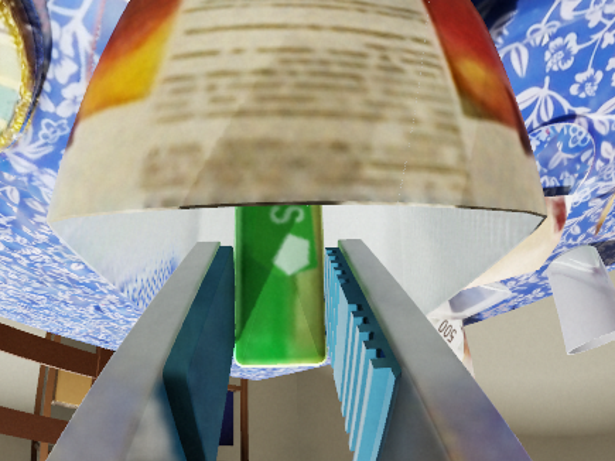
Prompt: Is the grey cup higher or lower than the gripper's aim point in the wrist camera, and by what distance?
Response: You need 7.5 centimeters down.

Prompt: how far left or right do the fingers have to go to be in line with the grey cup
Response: 26.7 centimeters right or so.

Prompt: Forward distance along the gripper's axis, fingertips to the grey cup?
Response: 13.3 centimeters from the fingertips.

